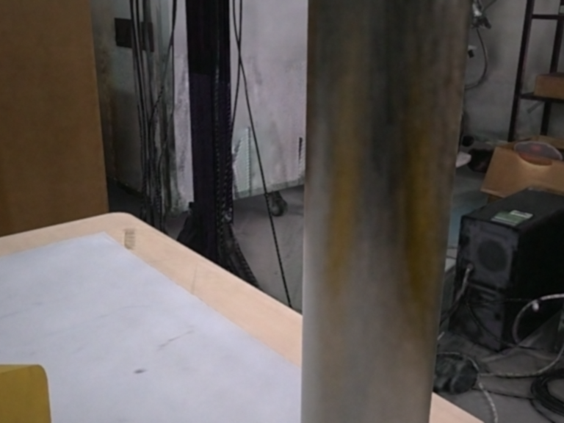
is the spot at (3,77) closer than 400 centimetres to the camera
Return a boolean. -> True
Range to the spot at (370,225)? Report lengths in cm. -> Roughly 7.1 centimetres from the viewpoint.
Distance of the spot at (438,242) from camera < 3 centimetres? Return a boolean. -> False
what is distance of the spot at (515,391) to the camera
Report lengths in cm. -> Around 148.0 centimetres.
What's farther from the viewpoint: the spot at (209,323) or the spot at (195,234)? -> It would be the spot at (195,234).
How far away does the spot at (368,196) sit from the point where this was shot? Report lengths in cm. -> The depth is 7.0 centimetres.
